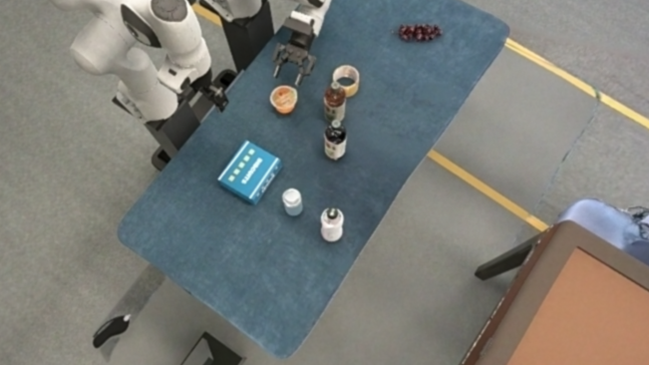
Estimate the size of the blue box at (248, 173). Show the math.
Real size ≈ 16.9 cm
Endpoints: (235, 193), (264, 150)
Apparent size = √((264 − 235)² + (193 − 150)²) = 52 px
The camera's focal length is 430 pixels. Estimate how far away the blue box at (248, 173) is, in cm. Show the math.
Distance from the camera = focal length × real size / apparent size = 430 × 16.9 / 52 = 139.7 cm
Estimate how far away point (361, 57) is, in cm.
152.2
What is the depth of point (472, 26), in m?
1.535
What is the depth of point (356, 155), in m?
1.429
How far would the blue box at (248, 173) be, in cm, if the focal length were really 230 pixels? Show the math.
Distance from the camera = focal length × real size / apparent size = 230 × 16.9 / 52 = 74.7 cm
